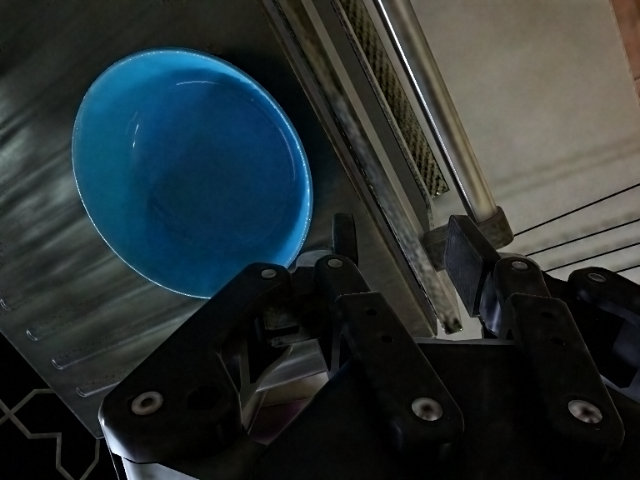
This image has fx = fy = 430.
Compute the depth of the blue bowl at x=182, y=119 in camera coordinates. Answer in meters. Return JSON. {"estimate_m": 0.220}
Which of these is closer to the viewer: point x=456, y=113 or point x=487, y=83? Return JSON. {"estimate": "point x=456, y=113"}
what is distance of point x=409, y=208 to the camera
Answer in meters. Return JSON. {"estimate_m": 0.240}
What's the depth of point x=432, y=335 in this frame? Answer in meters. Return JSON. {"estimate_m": 0.248}
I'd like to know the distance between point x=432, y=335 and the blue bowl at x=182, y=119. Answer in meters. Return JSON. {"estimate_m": 0.182}
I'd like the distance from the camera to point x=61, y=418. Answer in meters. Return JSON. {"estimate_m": 0.470}
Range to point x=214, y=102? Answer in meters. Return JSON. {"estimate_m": 0.213}
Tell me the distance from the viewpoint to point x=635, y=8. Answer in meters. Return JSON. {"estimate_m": 1.109}
